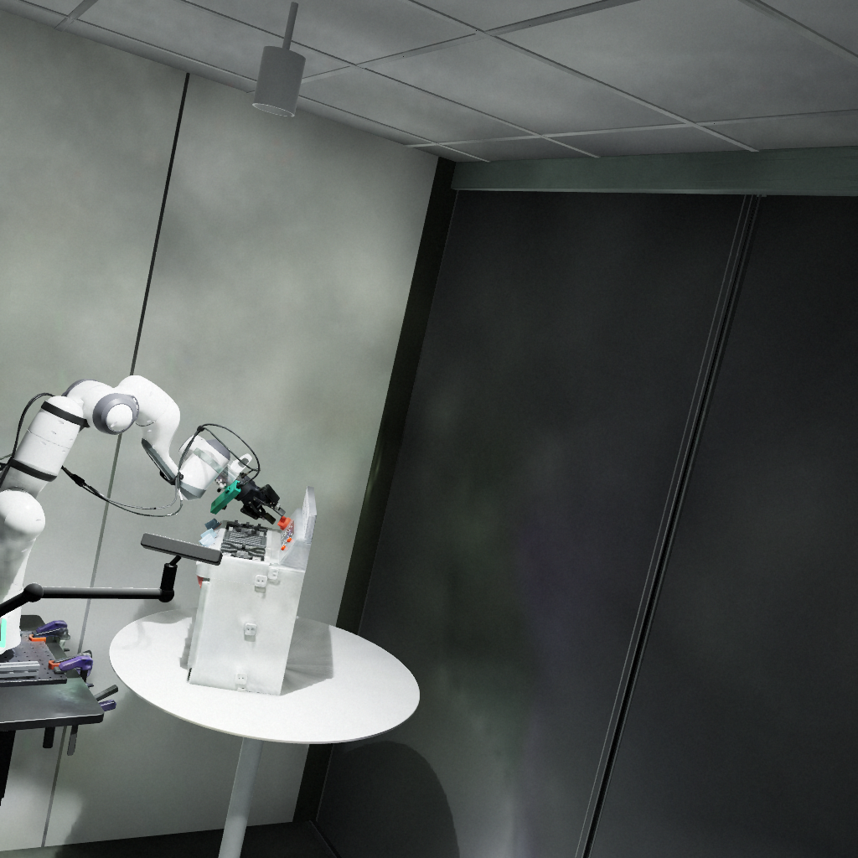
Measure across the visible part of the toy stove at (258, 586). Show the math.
Real size ~ 28.3 cm
Endpoints: (196, 574), (300, 595)
Apparent size = sqrt((300 - 196)**2 + (595 - 574)**2) = 106 px
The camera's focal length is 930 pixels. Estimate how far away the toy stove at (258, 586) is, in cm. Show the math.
Depth = focal length * real size / apparent size = 930 * 28.3 / 106 = 248.3 cm
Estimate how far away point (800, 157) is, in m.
2.21
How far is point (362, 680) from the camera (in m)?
2.80
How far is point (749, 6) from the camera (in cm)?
144.2
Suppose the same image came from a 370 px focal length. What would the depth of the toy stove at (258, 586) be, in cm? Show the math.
Depth = focal length * real size / apparent size = 370 * 28.3 / 106 = 98.8 cm
